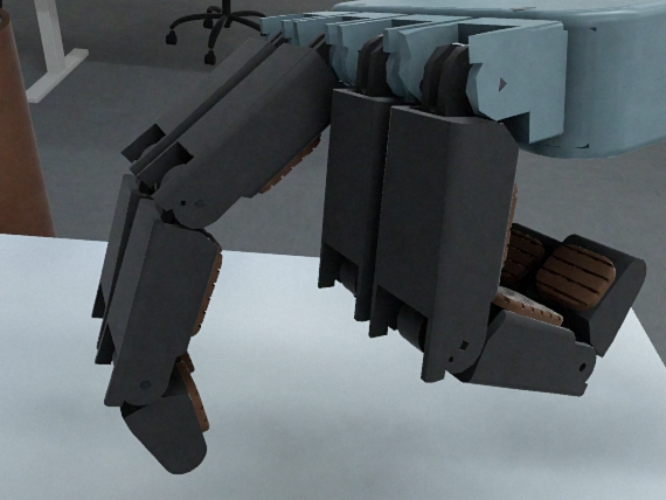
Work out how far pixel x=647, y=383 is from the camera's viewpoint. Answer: 44 centimeters.
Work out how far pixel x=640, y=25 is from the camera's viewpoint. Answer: 10 centimeters.
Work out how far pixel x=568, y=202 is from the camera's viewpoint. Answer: 199 centimeters.
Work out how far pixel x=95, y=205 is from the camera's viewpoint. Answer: 175 centimeters.
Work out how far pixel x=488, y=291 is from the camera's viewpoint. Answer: 12 centimeters.
